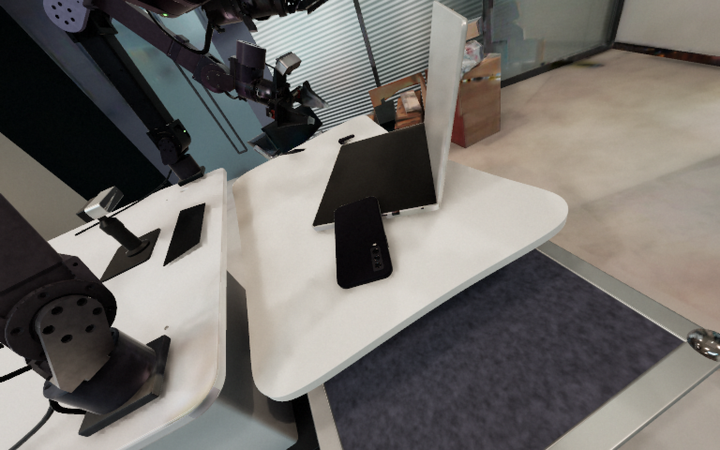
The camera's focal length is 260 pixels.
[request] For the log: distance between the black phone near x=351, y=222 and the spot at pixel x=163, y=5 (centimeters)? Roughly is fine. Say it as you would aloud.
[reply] Thirty-four centimetres
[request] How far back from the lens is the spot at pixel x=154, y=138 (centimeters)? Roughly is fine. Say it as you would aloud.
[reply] Sixty-four centimetres
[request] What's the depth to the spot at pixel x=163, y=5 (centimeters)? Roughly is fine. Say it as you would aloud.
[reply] Twenty-nine centimetres
